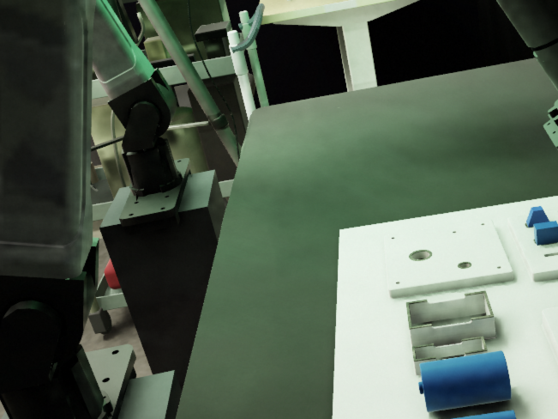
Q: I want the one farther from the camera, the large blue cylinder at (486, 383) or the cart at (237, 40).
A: That's the cart.
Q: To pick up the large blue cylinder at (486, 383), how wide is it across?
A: Approximately 0.033 metres.
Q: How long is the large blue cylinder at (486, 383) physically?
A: 0.061 metres or so.
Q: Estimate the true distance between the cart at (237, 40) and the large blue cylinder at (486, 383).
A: Straight line: 1.595 metres.
